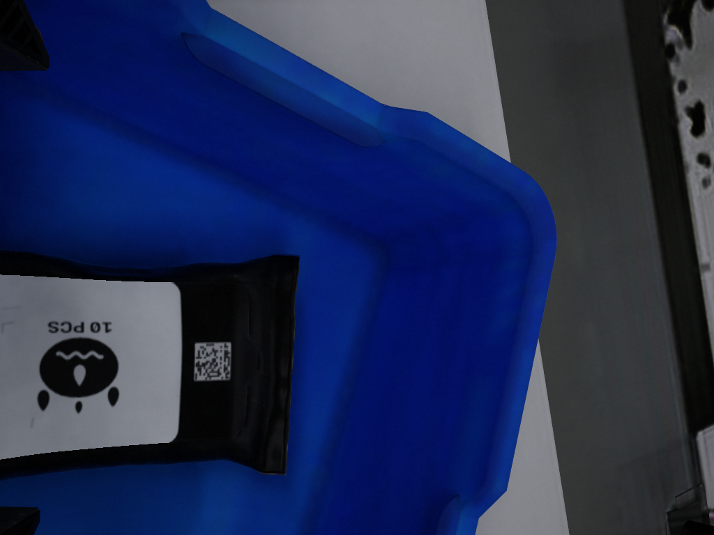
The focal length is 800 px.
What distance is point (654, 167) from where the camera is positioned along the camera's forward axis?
1.645 m

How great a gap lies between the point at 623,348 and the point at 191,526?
1398 mm

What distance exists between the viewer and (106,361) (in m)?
0.253

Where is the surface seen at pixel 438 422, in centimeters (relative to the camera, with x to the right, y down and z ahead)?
(3.1, 5.9, 30.1)

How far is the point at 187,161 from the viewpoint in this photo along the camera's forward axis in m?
0.307

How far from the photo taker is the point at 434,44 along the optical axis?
379 millimetres

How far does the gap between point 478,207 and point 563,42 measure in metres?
1.324

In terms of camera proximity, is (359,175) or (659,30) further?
(659,30)

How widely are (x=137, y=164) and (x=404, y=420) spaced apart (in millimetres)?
141

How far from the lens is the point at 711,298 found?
1.729 metres

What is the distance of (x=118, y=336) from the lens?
10.04 inches

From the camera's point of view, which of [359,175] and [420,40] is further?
[420,40]

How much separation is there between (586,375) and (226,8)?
1319 mm

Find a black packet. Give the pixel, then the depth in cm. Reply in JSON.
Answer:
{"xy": [132, 367], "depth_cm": 25.6}

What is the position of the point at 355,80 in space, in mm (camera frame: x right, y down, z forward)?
(-1, -83, 354)

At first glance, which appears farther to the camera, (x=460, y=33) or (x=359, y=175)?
(x=460, y=33)

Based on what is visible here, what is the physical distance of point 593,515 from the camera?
1.500 m

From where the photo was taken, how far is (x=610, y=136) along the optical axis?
1.576 metres
